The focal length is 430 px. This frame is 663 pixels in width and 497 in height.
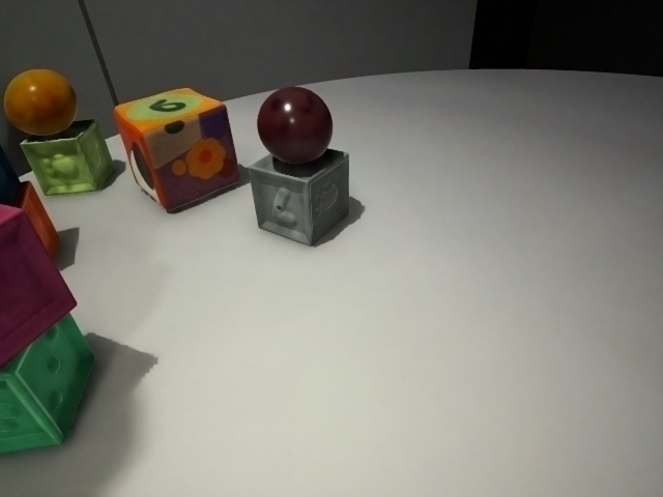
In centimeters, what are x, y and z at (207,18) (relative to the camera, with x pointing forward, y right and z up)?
(104.0, -30.4, 56.5)

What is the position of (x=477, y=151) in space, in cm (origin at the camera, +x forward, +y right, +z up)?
(43.4, 14.3, 9.6)

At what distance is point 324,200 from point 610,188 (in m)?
0.237

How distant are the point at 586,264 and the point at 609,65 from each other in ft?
3.007

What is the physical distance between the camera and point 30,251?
0.174m

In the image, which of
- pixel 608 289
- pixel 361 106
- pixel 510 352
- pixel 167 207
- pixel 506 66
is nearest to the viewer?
pixel 510 352

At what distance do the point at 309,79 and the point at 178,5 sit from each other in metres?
0.365

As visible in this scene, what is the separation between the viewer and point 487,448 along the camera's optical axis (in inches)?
7.55

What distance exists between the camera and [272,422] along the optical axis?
0.205 m

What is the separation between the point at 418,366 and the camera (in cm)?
22.9

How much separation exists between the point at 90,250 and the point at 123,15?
92.1cm

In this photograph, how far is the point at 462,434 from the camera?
19.7 centimetres

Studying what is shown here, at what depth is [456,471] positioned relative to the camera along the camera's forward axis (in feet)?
0.605

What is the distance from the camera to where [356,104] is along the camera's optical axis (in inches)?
22.53

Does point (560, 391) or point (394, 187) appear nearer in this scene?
point (560, 391)

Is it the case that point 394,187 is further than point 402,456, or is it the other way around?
point 394,187

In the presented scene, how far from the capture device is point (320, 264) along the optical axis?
0.989 feet
